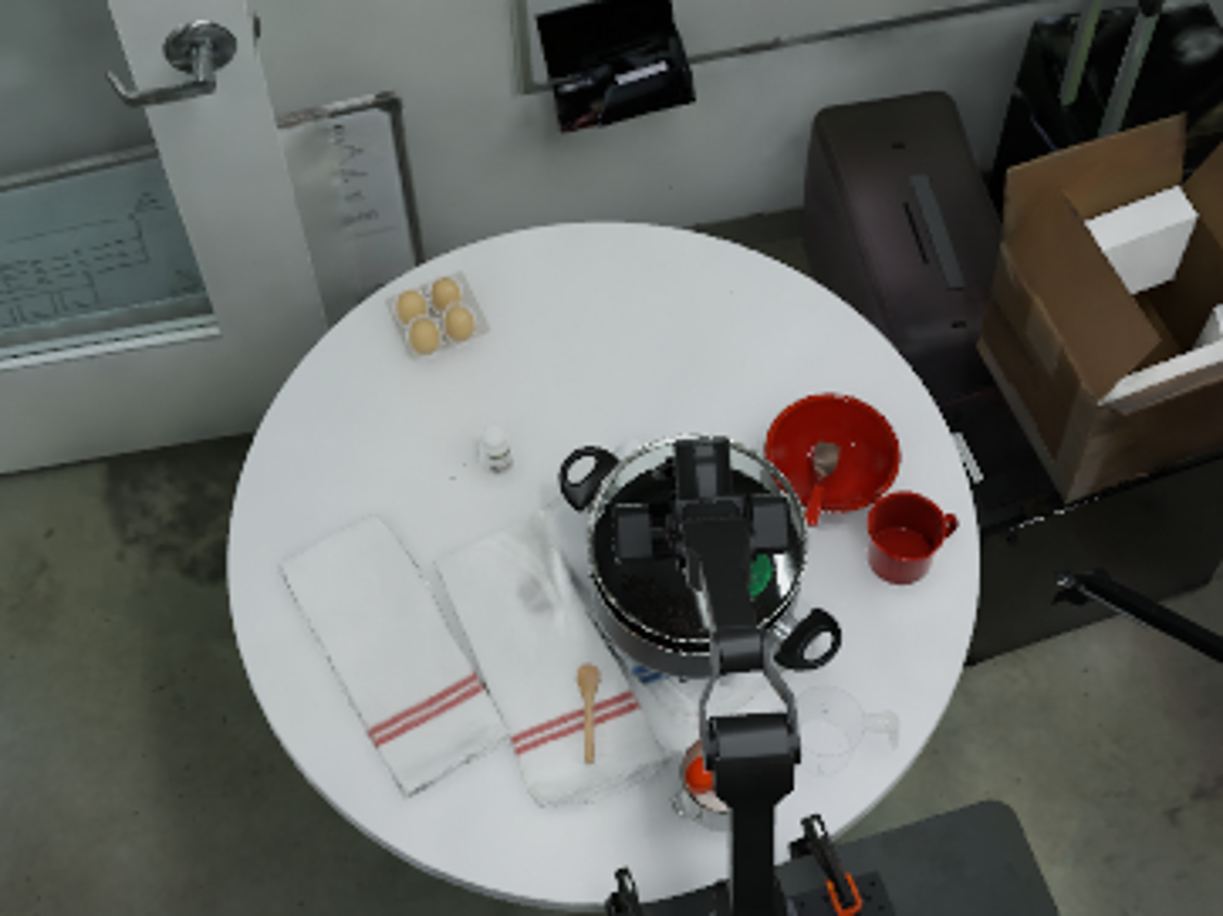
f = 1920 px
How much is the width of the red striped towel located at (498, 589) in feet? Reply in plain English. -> The real-world width of the red striped towel located at (498, 589) is close to 0.5ft.
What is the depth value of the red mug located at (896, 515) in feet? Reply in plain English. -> The red mug located at (896, 515) is at a depth of 7.4ft.
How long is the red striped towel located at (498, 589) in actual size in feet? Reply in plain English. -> Measured along its longest side, the red striped towel located at (498, 589) is about 1.1ft.
